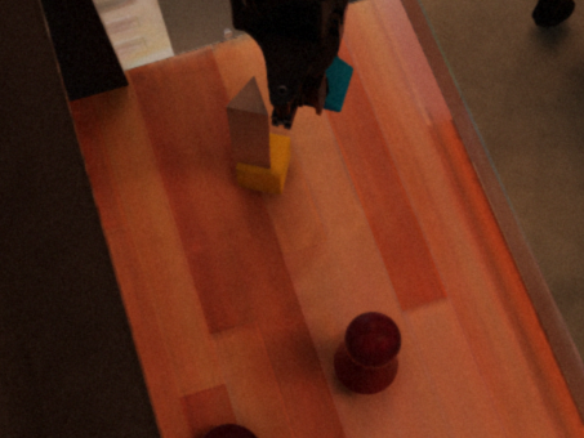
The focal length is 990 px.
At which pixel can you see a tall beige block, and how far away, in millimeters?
(245, 119), 567 millimeters

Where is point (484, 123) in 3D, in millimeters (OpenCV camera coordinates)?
(244, -122, 1272)

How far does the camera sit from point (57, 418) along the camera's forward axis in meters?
0.23

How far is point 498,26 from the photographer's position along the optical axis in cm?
132.5

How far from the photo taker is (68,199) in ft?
0.83

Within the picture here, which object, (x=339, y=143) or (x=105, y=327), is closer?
(x=105, y=327)

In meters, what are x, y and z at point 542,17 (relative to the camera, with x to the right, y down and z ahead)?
(0.320, -0.258, 1.289)

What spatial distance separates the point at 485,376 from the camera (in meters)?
0.61

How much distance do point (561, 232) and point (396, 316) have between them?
0.65 meters

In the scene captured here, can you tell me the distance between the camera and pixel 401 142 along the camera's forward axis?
66.5 cm

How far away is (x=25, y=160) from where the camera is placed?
258 mm

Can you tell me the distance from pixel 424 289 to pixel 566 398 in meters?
0.11

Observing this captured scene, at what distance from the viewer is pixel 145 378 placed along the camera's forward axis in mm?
242

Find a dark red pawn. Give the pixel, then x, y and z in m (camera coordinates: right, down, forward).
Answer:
(366, 361), at (0.040, 0.077, 0.532)

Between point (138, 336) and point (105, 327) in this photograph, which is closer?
point (105, 327)

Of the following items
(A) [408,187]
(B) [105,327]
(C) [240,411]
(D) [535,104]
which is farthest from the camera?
(D) [535,104]

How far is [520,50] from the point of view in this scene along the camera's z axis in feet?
4.30

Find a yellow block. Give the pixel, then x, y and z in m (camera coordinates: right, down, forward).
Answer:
[259,179], at (-0.021, -0.025, 0.633)

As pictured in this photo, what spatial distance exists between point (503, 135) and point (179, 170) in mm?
702

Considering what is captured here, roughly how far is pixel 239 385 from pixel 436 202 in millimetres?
175
